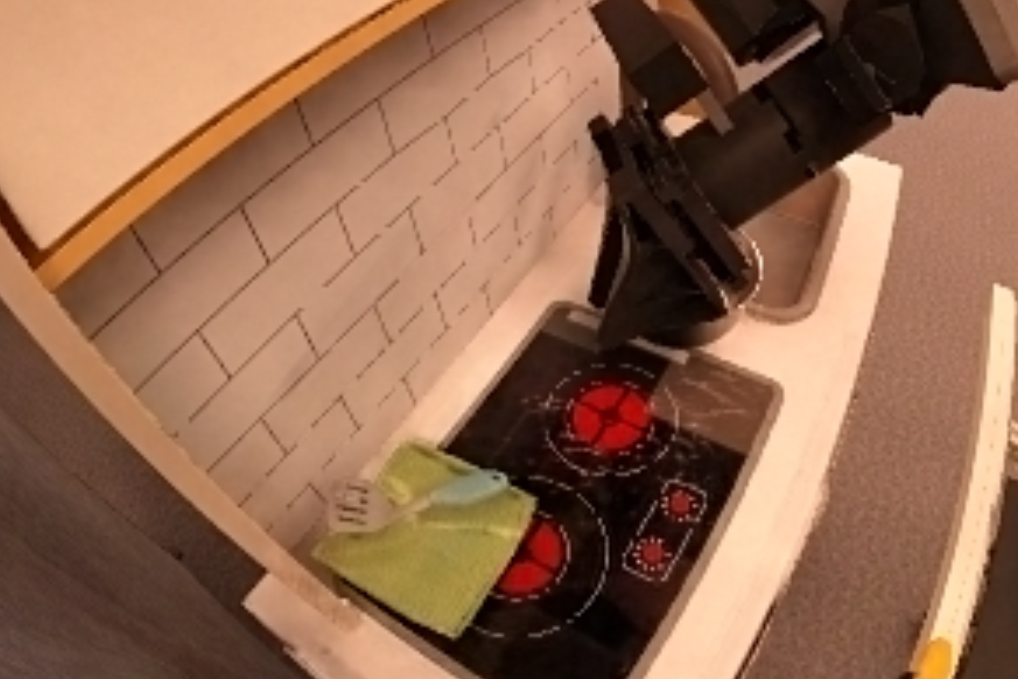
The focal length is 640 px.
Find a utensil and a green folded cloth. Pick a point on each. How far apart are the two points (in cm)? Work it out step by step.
Utensil: at (453, 498), depth ≈ 38.0 cm
Green folded cloth: at (453, 575), depth ≈ 35.6 cm
Offset in the image plane ≈ 4.2 cm
Depth offset = 38.0 − 35.6 = 2.4 cm
Total distance = √(offset in the image plane² + depth offset²) = √(4.2² + 2.4²) = 4.8 cm
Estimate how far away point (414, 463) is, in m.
0.42
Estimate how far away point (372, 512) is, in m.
0.39
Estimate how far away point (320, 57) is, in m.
0.21
